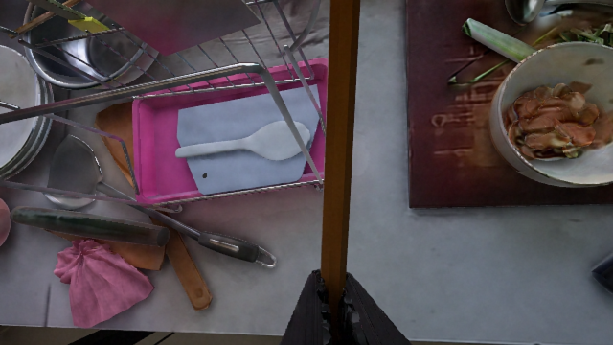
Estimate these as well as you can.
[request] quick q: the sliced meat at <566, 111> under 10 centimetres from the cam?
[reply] no
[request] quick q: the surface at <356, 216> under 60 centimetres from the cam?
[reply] yes
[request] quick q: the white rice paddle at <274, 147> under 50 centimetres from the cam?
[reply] yes
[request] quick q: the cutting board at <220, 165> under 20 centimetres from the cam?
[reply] no
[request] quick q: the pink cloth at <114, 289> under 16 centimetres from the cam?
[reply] no
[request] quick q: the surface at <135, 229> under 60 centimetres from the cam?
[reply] yes
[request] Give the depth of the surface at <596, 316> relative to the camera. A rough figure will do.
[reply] Roughly 33 centimetres from the viewpoint.
